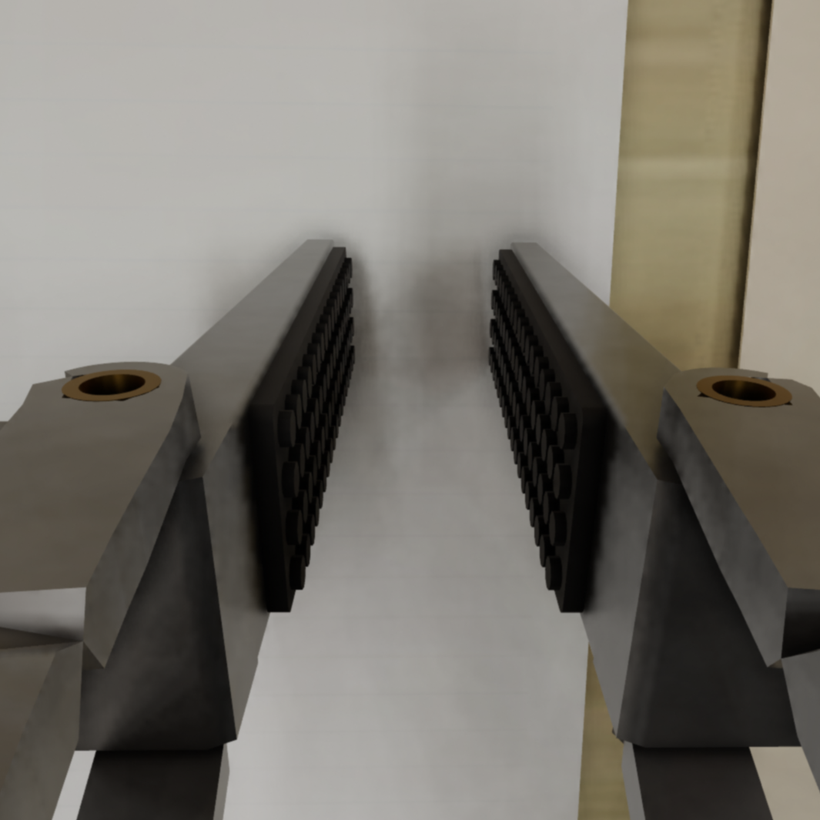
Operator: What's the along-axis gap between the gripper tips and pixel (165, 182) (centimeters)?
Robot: 2.1 centimeters.
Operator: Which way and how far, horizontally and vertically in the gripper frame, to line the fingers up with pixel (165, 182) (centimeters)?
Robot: 4.5 centimeters left / 1.8 centimeters up.
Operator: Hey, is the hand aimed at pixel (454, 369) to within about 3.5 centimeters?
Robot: Yes.
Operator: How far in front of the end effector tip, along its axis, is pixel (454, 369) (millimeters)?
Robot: 14 millimeters.
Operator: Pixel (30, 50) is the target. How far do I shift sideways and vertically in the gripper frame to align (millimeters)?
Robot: 66 millimeters left / 39 millimeters up.
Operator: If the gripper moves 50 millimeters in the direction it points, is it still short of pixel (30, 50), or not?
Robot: No.
